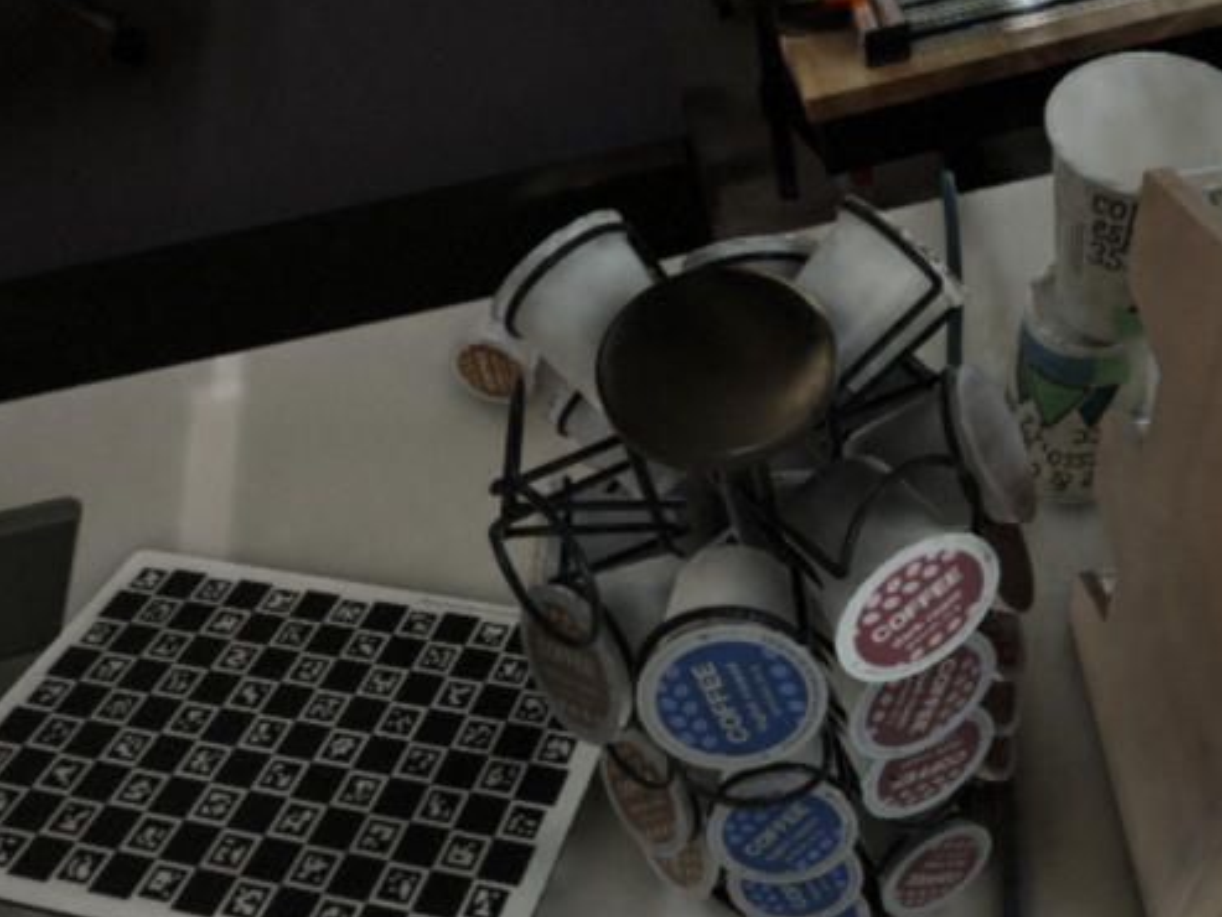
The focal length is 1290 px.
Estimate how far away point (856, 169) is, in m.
1.183
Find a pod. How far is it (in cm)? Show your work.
Pixel: (982, 449)
Edges: (961, 364), (1021, 525)
Size in pixels = √((1021 − 961)² + (525 − 364)²) = 172 px
Physical size ≈ 4.9 cm
Depth = focal length × physical size ÷ size in pixels = 1290 × 4.9 ÷ 172 = 36.8 cm
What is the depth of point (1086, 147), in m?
0.593
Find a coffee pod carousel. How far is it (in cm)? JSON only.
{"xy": [732, 387], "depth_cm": 33.7}
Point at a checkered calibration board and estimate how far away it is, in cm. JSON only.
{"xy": [293, 833], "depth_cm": 56.9}
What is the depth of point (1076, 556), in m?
0.672
